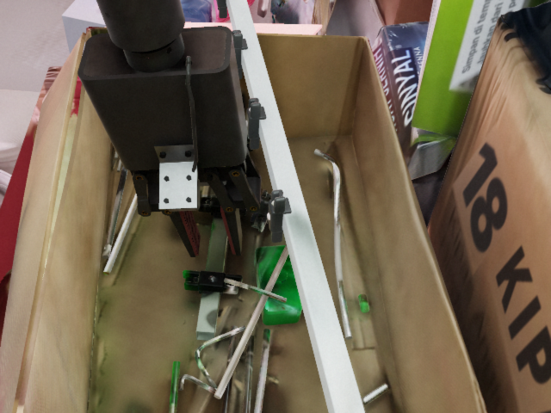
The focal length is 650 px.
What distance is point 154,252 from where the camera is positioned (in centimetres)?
62.0

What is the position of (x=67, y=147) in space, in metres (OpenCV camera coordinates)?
(-0.226, -0.064, 0.704)

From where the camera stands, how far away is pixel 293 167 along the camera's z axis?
19.22 inches

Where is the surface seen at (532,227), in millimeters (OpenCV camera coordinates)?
(150, 12, 377)

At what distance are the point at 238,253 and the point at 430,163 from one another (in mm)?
191

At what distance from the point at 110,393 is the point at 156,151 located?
0.213 metres

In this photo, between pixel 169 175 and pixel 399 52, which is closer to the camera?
pixel 169 175

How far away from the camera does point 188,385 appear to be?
0.538 m

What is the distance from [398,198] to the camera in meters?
0.551

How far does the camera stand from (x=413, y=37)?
0.673m

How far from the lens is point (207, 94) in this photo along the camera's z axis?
41.0cm

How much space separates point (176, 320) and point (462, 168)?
0.911 ft

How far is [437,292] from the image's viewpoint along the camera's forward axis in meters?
0.458

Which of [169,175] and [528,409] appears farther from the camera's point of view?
[169,175]

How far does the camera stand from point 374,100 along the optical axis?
2.026 feet

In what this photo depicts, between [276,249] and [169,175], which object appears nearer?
[169,175]

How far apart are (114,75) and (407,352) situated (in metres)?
0.314
